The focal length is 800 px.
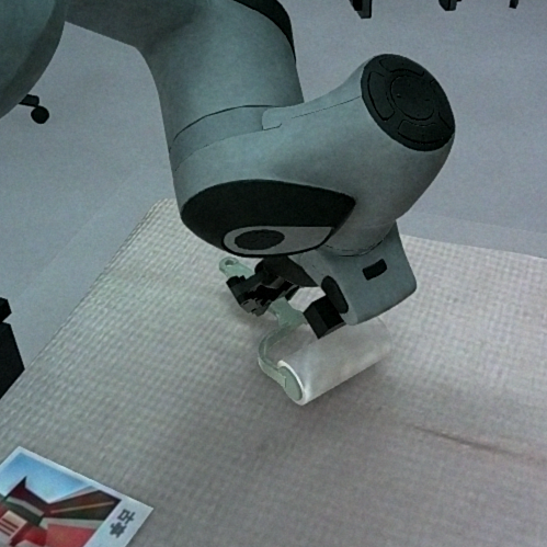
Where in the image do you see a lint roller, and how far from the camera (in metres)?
[366,342], 0.711 metres

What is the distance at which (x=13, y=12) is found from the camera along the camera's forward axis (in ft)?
1.063

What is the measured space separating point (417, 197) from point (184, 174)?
0.155 m

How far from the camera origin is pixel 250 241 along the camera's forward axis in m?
0.512

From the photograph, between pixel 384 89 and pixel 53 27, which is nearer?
pixel 53 27

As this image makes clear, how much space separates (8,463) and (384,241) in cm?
37.2

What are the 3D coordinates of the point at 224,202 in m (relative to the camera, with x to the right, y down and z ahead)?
(-0.030, -0.043, 0.481)

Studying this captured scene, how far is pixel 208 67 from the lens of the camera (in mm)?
501

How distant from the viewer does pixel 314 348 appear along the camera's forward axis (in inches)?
27.70

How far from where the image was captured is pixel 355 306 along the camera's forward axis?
1.947 feet

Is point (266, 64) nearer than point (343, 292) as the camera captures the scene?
Yes

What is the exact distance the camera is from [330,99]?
0.482m

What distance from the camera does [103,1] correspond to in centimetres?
45.6

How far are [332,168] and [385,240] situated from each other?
141mm

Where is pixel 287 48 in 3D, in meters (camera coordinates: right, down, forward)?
(0.010, -0.148, 0.532)

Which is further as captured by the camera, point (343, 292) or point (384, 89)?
point (343, 292)

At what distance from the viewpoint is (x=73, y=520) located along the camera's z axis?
2.087 ft

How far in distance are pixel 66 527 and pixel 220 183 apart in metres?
0.327
